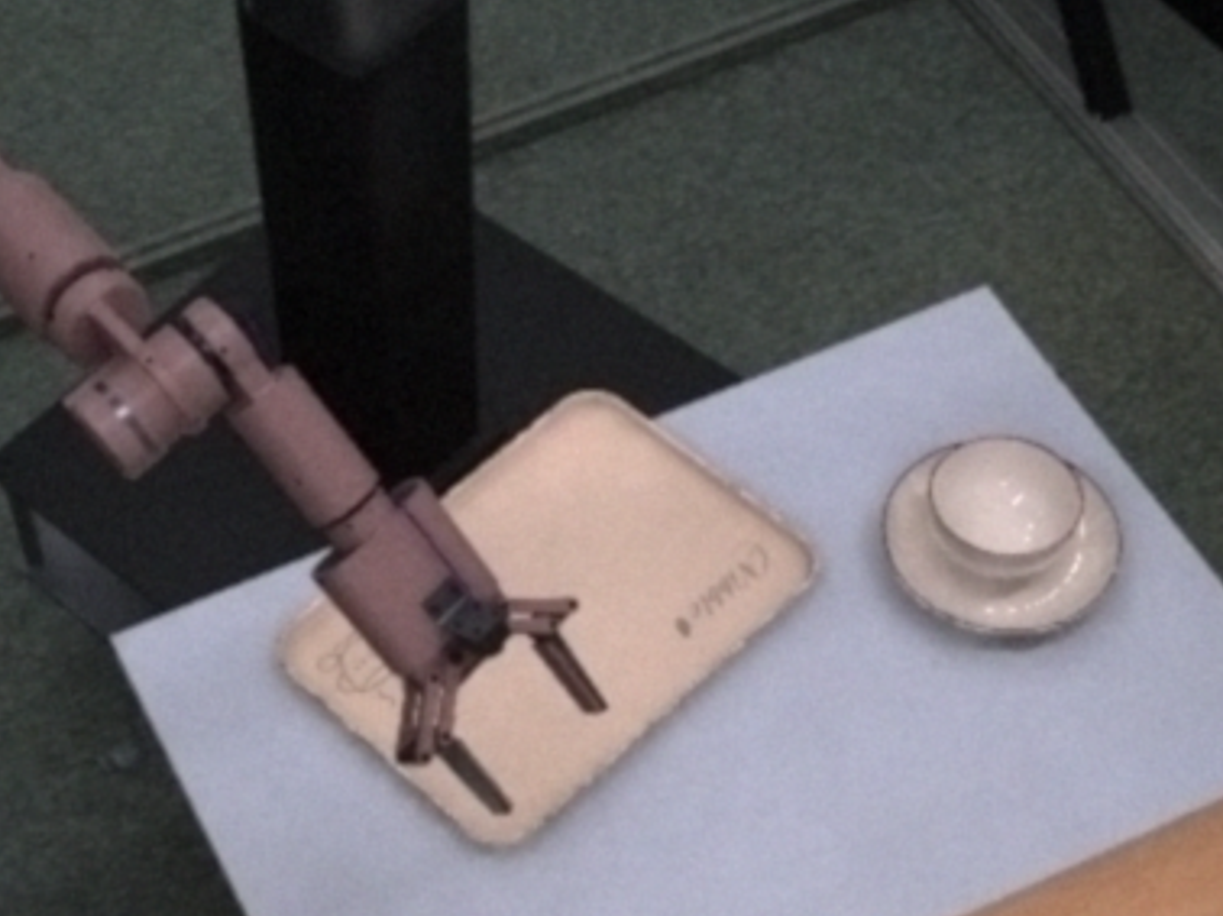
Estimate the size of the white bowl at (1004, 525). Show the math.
Actual size ≈ 11.6 cm
Opposite edges: (929, 506), (1083, 506)
Size in pixels = 1083 − 929 = 154 px
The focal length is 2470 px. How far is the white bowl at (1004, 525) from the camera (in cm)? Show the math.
Distance from the camera = focal length × actual size / size in pixels = 2470 × 11.6 / 154 = 186.1 cm
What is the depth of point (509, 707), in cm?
190.1
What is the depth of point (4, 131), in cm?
316.2
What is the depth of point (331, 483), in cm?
142.8
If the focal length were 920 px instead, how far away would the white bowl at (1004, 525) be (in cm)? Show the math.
Distance from the camera = focal length × actual size / size in pixels = 920 × 11.6 / 154 = 69.3 cm
